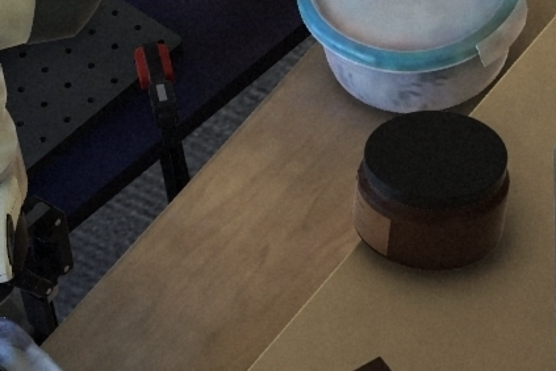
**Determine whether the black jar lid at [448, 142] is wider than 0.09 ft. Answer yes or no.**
yes

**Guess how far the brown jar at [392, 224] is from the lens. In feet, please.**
6.0 ft

